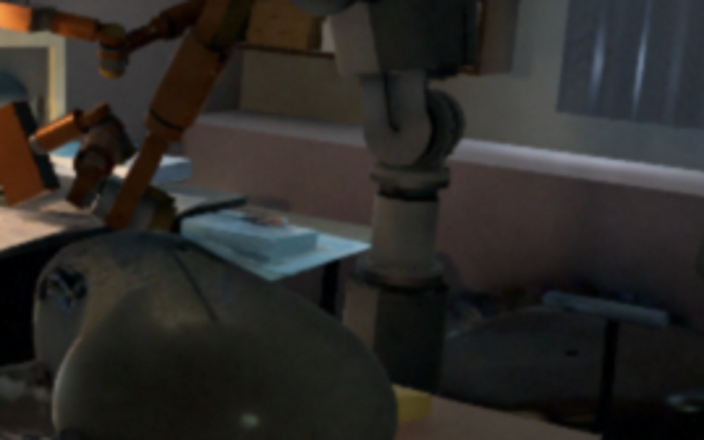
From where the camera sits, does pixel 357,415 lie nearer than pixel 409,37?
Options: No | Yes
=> Yes
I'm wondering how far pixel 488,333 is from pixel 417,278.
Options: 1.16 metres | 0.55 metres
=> 1.16 metres
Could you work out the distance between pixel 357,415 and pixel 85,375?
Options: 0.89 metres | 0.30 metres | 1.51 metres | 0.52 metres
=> 0.30 metres
